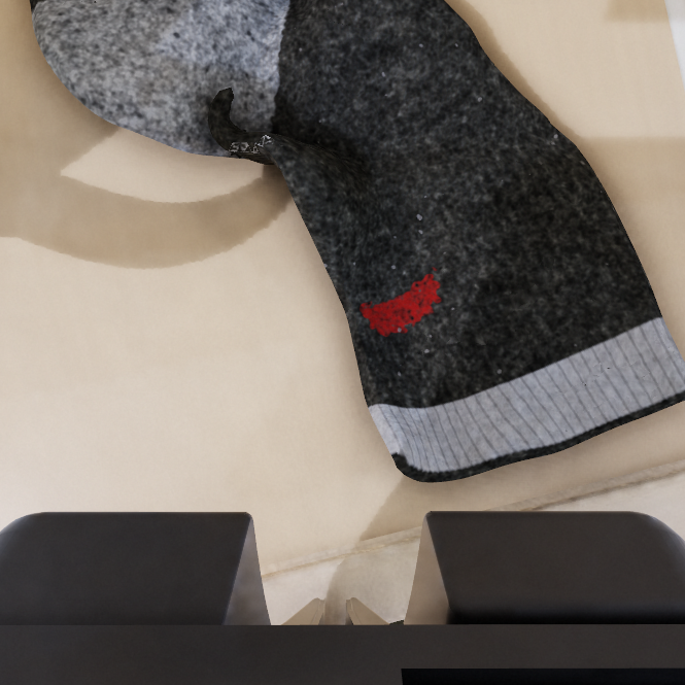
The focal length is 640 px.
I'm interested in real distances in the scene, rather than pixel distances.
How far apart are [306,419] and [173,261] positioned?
0.051 m

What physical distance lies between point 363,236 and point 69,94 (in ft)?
0.264

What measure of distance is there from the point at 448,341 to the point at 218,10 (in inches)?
3.57

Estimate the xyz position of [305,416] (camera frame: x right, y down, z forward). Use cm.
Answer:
(-0.9, 1.9, 16.0)

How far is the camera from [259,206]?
15.8 cm

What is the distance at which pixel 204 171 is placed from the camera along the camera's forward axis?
0.515 feet

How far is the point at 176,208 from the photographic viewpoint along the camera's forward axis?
0.157 m

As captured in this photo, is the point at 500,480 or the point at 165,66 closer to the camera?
the point at 165,66

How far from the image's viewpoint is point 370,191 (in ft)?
0.487

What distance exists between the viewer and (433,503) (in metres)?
0.161

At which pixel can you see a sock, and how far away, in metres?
[556, 344], 0.145 metres

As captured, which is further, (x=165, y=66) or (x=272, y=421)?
(x=272, y=421)

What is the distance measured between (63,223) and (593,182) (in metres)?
0.127

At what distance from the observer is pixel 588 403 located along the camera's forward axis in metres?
0.142

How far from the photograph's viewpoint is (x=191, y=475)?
15.9cm

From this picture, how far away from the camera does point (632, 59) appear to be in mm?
158

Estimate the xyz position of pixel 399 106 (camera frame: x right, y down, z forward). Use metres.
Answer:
(0.013, -0.055, 0.148)
